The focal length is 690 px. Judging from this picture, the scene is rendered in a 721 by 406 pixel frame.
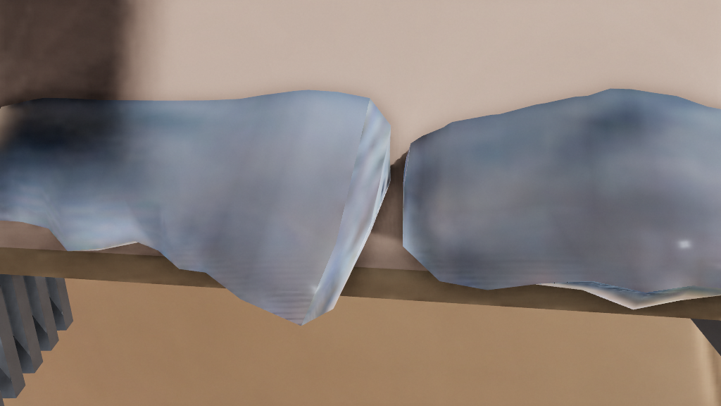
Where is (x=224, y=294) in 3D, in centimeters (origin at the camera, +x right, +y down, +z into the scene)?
(-5.6, 3.8, 28.3)

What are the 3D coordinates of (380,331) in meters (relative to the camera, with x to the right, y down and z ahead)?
(0.008, 0.051, 0.273)

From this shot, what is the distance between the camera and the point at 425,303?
26.6 centimetres

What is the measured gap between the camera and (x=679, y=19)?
0.031 m

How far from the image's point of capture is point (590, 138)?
0.031 meters

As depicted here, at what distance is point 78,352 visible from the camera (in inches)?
12.07

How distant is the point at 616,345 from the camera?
25.6 cm

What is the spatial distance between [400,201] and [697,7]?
0.055ft

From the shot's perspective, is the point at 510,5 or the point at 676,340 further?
the point at 676,340

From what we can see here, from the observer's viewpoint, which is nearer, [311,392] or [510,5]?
[510,5]

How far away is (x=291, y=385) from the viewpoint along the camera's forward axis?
0.949 feet

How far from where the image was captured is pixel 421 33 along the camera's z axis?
33 millimetres

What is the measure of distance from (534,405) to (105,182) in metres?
0.262

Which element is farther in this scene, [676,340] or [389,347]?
[389,347]

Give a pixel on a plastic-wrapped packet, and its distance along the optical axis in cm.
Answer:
(581,213), 2.9 cm

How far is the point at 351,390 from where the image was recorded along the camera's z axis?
284 millimetres

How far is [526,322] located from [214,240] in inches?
9.62

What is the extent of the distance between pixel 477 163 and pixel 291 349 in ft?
0.858
